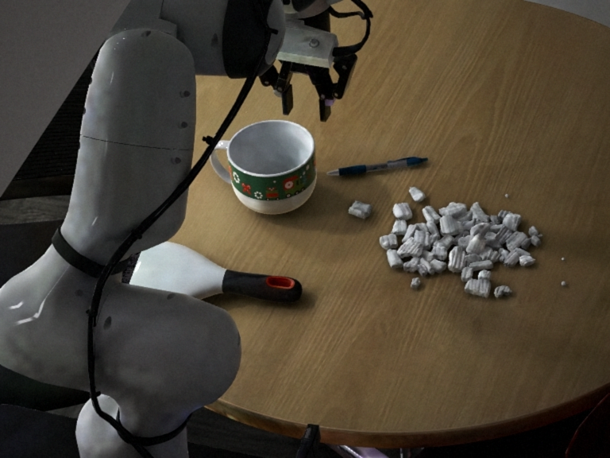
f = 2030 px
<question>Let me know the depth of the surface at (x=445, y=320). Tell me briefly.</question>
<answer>Roughly 2.61 m from the viewpoint.</answer>
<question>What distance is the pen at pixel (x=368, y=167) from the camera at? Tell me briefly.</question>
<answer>Roughly 2.83 m from the viewpoint.</answer>
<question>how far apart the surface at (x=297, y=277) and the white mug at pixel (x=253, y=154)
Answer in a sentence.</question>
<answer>It comes to 0.22 m.</answer>
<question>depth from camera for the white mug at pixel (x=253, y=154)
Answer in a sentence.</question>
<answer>It's about 2.82 m away.</answer>
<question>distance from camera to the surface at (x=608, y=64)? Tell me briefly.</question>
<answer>Looks like 2.98 m.</answer>
